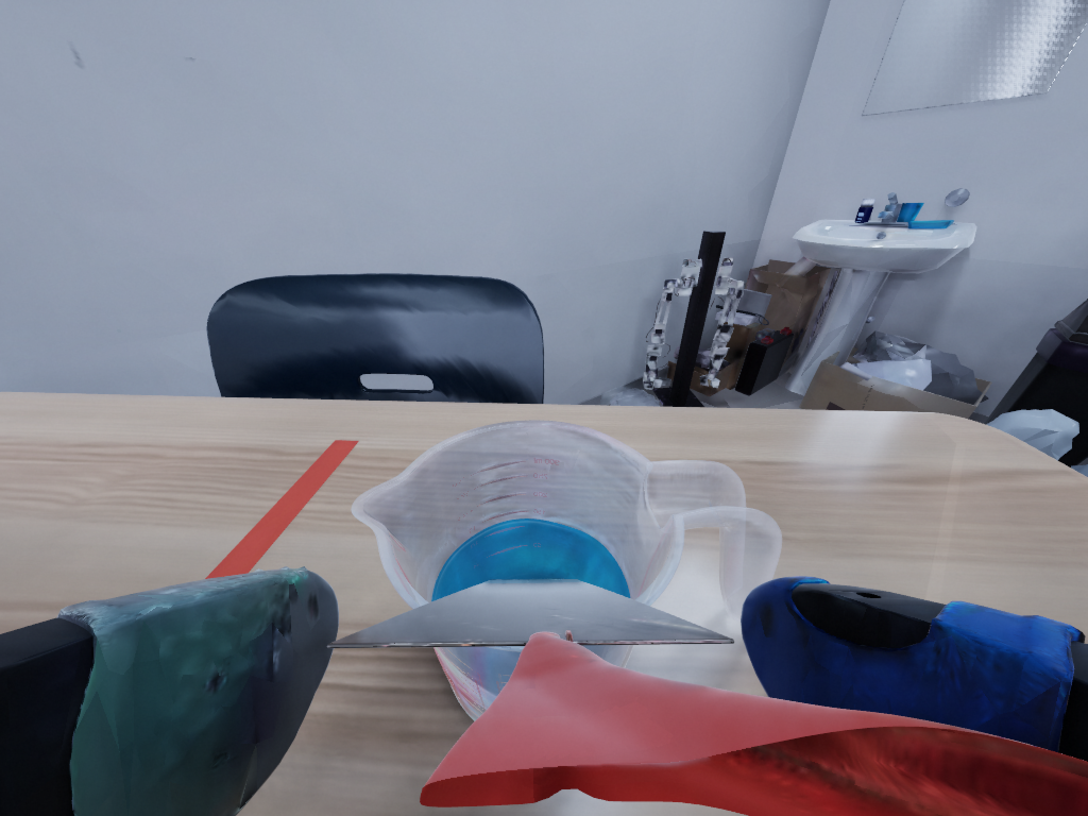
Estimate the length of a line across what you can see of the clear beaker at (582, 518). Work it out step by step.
True span ≈ 13.7 cm
Opposite edges: (350, 509), (778, 526)
Apparent span = √((778 − 350)² + (526 − 509)²) = 428 px
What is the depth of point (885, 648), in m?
0.036
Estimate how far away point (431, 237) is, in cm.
92.6
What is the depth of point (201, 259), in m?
0.692
